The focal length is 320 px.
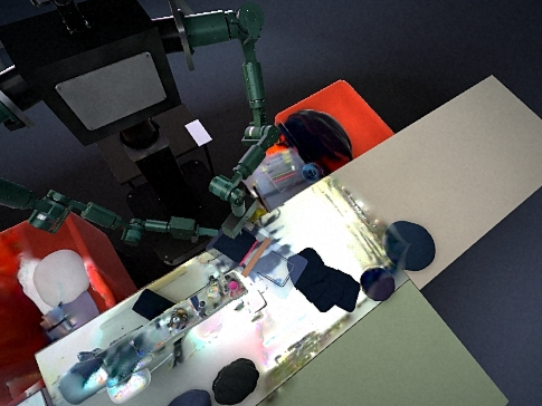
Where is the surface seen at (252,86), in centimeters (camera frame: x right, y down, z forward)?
(-6.0, -38.8, 107.3)

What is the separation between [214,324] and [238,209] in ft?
1.524

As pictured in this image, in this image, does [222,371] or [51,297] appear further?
[51,297]

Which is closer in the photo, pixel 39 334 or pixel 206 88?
pixel 39 334

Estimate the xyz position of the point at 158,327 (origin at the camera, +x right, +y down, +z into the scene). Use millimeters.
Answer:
(-331, 370, 961)

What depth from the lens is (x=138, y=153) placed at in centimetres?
119.1

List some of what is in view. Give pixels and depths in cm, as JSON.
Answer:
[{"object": "translucent sheet", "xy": [275, 266], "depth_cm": 126.1}, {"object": "white sewing machine", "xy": [96, 375], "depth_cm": 89.7}]

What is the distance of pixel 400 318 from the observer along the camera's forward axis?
3.968 ft

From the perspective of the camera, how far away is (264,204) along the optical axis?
171.2 cm

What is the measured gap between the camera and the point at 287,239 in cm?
132.7

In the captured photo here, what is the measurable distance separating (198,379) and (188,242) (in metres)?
0.743

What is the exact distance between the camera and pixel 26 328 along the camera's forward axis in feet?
4.470

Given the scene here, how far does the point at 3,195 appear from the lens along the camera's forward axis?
892 mm

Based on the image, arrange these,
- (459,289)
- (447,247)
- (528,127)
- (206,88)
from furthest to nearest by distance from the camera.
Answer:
(206,88) → (459,289) → (528,127) → (447,247)

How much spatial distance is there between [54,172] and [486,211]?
2.629m

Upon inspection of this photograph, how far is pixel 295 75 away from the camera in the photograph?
2.716m

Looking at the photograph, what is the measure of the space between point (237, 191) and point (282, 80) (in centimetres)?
197.1

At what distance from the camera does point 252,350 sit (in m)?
1.153
